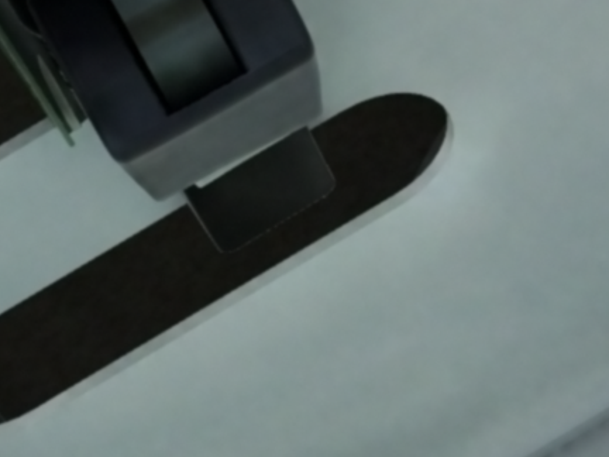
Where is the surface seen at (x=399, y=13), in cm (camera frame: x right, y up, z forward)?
(1.5, 3.3, 34.9)

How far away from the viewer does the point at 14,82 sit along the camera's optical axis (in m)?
2.334

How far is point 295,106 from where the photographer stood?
284mm

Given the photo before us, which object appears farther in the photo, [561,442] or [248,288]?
[561,442]

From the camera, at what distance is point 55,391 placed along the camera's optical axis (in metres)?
2.020

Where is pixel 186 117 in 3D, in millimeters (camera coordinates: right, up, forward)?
(-13, 13, 254)

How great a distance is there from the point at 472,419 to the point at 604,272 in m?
0.042

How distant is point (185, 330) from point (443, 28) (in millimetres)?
71

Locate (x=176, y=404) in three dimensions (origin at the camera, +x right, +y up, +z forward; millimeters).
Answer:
(-23, -31, 399)

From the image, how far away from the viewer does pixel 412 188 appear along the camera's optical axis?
1.262ft

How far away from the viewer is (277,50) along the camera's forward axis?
253 mm

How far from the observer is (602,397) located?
45.5 centimetres

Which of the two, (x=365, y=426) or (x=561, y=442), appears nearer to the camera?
(x=365, y=426)

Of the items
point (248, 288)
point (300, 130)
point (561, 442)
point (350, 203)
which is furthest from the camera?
point (350, 203)

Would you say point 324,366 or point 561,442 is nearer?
point 324,366

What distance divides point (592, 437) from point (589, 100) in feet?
0.331

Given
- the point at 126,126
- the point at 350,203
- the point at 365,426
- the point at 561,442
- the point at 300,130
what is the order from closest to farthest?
the point at 126,126, the point at 300,130, the point at 365,426, the point at 561,442, the point at 350,203

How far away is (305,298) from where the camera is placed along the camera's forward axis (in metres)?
0.392

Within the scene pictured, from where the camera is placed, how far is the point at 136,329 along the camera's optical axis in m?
2.032

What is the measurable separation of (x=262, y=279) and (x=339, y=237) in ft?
0.049

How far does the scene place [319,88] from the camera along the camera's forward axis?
282 mm

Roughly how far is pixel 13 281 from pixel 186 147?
97mm
